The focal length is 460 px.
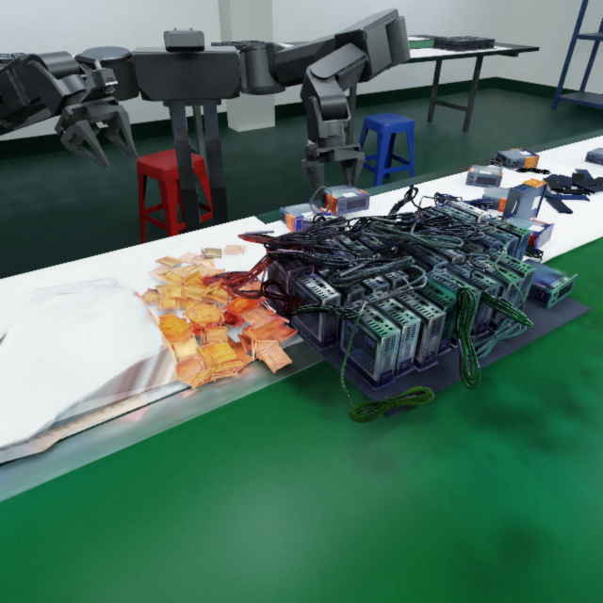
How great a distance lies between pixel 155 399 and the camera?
543mm

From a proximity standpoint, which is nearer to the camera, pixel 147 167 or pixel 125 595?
pixel 125 595

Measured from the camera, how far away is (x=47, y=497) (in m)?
0.441

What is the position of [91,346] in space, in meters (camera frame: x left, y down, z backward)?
(0.263, 0.056, -0.582)

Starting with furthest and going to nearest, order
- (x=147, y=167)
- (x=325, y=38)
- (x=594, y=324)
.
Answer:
(x=147, y=167) > (x=325, y=38) > (x=594, y=324)

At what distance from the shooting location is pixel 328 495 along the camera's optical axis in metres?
0.445

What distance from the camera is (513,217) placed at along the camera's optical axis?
35.84 inches

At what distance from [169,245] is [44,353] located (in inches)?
13.38

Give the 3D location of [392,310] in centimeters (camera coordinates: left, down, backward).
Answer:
(-10.8, 1.1, -55.0)

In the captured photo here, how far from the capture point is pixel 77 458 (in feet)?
1.560

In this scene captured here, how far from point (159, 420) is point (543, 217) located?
2.855 feet

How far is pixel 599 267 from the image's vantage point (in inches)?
31.95

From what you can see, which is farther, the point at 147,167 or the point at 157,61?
the point at 147,167

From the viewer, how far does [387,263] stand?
58.8 centimetres

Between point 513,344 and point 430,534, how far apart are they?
1.022 feet

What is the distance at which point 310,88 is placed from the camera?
36.21 inches

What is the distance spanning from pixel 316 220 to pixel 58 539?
0.542 meters
